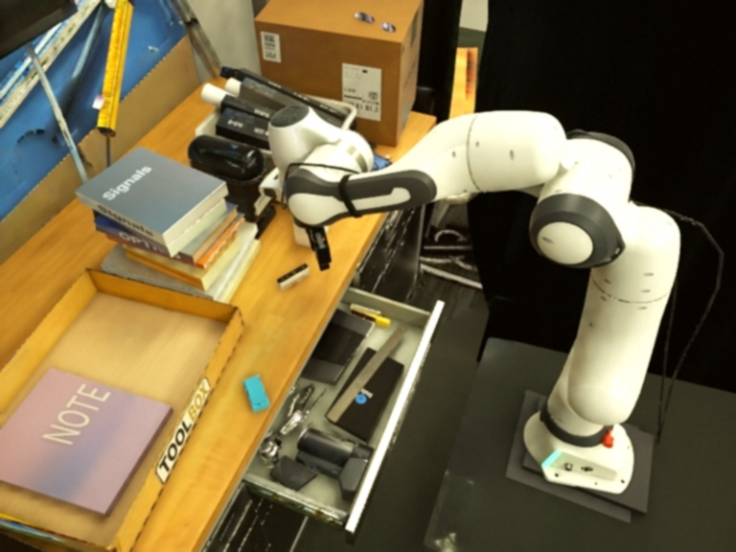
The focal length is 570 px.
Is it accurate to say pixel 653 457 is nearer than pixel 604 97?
Yes

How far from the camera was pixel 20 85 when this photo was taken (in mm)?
1237

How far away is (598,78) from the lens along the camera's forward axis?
4.284ft

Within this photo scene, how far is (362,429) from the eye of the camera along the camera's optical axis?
46.34 inches

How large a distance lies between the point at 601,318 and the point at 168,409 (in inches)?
30.15

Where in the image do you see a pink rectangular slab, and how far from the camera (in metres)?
(76, 430), 1.019 metres

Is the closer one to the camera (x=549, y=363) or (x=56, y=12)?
(x=56, y=12)

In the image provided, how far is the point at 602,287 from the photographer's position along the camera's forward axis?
2.670 ft

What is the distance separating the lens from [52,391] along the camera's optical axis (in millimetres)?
1072

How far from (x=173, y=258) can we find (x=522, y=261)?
1.090 metres

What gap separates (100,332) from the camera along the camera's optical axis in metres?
1.184

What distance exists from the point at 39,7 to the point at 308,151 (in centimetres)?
63.3

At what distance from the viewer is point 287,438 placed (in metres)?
1.208

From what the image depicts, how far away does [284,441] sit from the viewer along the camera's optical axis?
120.4cm

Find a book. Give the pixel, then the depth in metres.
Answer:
[200,244], 1.116 metres

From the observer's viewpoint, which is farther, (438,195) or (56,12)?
(56,12)

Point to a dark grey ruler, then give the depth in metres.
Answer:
[366, 377], 1.267 metres

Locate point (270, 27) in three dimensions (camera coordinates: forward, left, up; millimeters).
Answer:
(1444, 248, 633)

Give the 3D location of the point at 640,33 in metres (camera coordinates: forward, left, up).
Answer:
(1.203, -0.578, 0.515)

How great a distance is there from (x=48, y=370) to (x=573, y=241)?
989 millimetres
